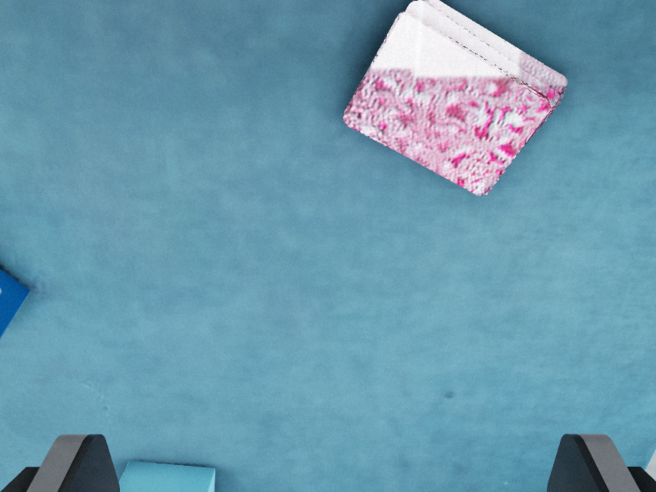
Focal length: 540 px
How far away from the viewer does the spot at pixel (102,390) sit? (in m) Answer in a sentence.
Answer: Relative to the camera, the spot at pixel (102,390) sits at a depth of 0.391 meters.
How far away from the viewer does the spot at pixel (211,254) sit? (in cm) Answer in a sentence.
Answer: Measured from the camera, the spot at pixel (211,254) is 33.2 centimeters away.
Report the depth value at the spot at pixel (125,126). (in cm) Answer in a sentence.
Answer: The spot at pixel (125,126) has a depth from the camera of 29.2 centimeters.
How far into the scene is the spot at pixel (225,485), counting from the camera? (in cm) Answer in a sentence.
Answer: The distance between the lens and the spot at pixel (225,485) is 44.4 centimeters.
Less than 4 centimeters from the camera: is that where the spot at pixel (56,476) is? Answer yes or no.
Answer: No.
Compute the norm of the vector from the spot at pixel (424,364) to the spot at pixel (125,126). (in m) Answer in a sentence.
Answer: As the crow flies, the spot at pixel (424,364) to the spot at pixel (125,126) is 0.243 meters.
